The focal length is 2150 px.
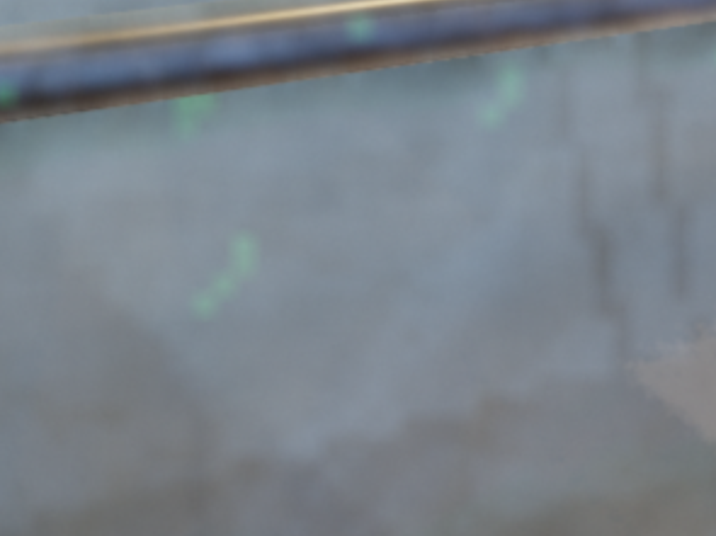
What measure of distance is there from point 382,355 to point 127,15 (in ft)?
0.461

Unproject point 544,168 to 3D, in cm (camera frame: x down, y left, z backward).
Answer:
(-1.8, -3.4, -39.9)

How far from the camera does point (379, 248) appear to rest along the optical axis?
0.384m

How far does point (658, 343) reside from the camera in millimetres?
463

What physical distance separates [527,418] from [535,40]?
0.475 feet

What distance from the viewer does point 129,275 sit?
348mm

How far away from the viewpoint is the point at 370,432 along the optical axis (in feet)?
1.371

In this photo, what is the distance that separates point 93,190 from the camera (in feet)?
1.085

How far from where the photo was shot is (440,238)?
0.393 m

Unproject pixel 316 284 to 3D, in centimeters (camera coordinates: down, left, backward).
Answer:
(0.3, 0.7, -37.9)

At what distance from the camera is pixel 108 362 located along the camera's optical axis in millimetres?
358

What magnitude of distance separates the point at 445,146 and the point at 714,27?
62 mm

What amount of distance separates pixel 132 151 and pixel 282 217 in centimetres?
4.0

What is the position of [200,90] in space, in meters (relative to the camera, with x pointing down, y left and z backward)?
(-0.023, 0.021, -0.285)

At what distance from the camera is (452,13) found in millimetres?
307

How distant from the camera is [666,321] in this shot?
459 mm
